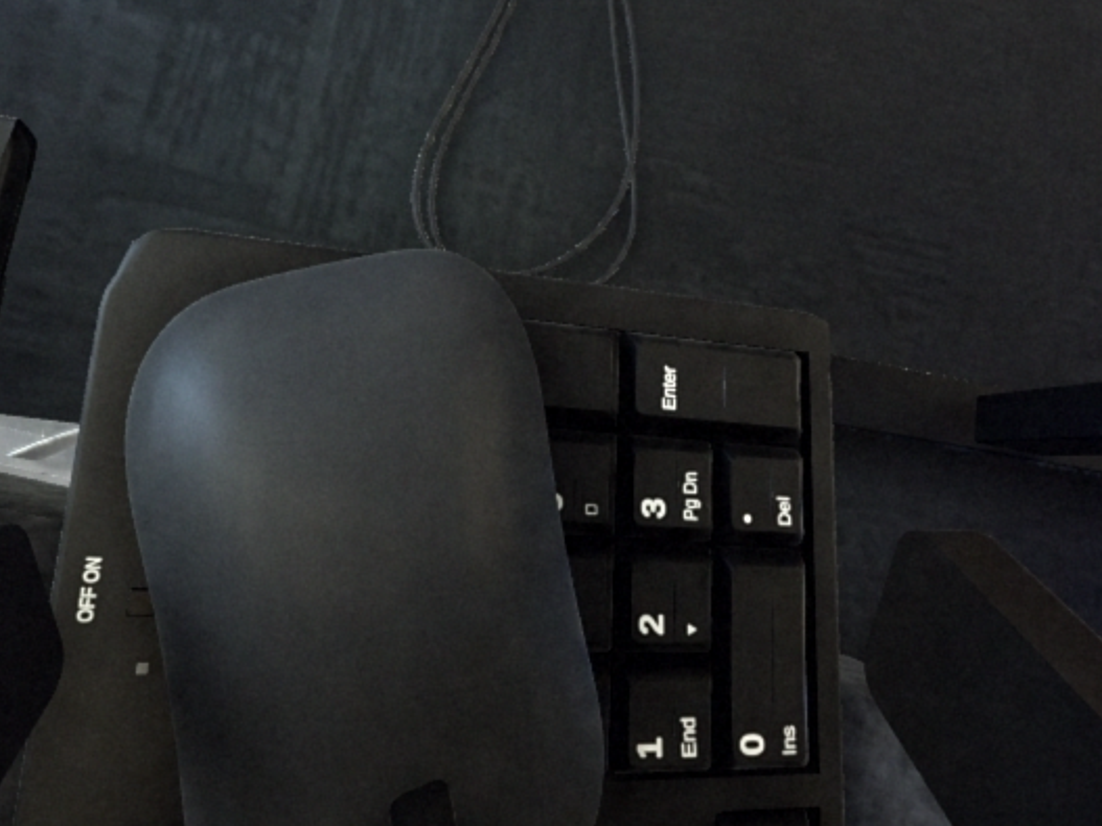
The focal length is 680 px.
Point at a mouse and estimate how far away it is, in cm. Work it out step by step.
Pixel: (385, 699)
Opposite edges: (163, 662), (574, 593)
Apparent size = √((574 − 163)² + (662 − 593)²) = 417 px
Real size ≈ 4.9 cm
Distance from the camera = focal length × real size / apparent size = 680 × 4.9 / 417 = 8.0 cm
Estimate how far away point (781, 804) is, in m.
0.119
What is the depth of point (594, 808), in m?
0.095
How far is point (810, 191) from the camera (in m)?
0.770
